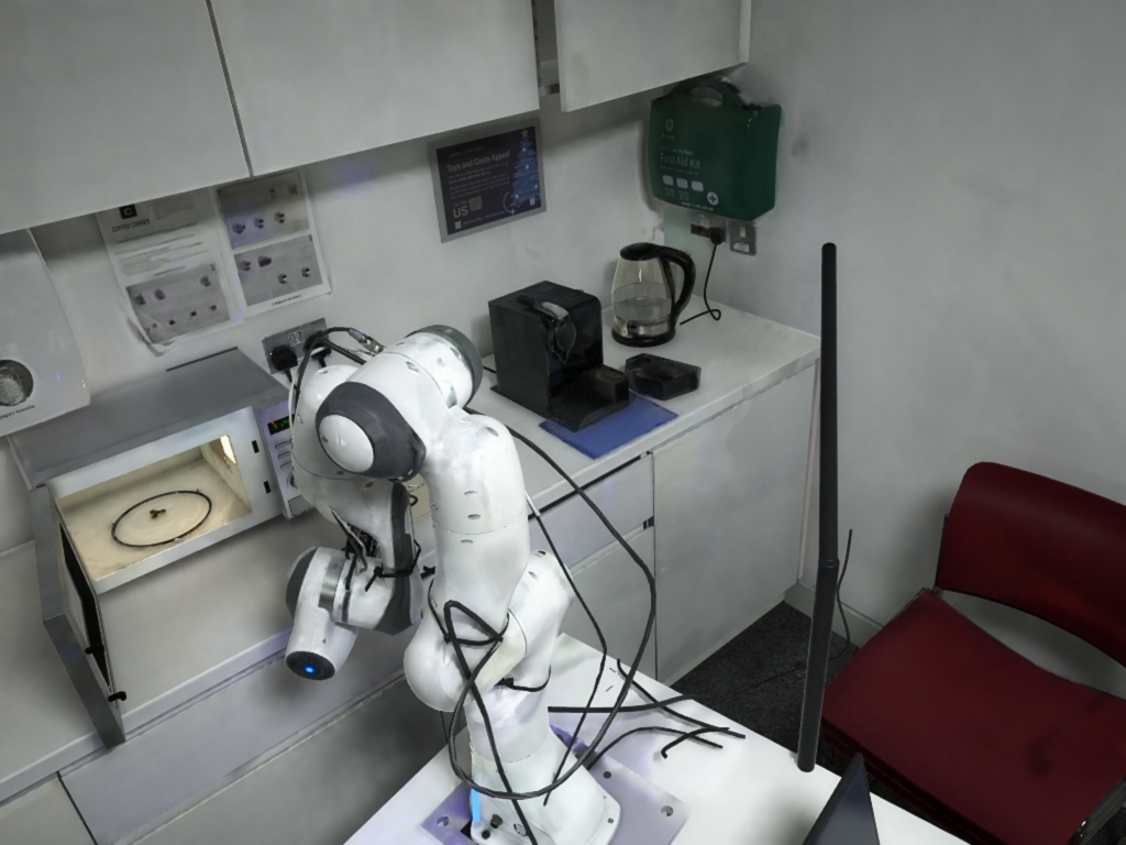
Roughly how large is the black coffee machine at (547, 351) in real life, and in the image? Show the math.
True size: about 34.8 cm
Opposite edges: (522, 288), (578, 428)
Apparent size = sqrt((578 - 522)^2 + (428 - 288)^2) = 151 px
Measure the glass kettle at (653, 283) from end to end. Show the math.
True size: about 26.2 cm
Opposite edges: (640, 347), (662, 245)
Apparent size = sqrt((662 - 640)^2 + (347 - 245)^2) = 104 px
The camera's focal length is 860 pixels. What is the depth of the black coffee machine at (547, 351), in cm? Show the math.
Depth = focal length * true size / apparent size = 860 * 34.8 / 151 = 198.2 cm
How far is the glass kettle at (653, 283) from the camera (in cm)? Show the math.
Depth = focal length * true size / apparent size = 860 * 26.2 / 104 = 216.7 cm
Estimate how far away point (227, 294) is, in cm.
172.0
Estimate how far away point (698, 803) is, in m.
1.229
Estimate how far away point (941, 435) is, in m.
2.015
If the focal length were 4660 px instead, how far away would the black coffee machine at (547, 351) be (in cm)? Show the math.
Depth = focal length * true size / apparent size = 4660 * 34.8 / 151 = 1074.0 cm
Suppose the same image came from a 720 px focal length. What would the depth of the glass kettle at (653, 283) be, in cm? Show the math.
Depth = focal length * true size / apparent size = 720 * 26.2 / 104 = 181.4 cm
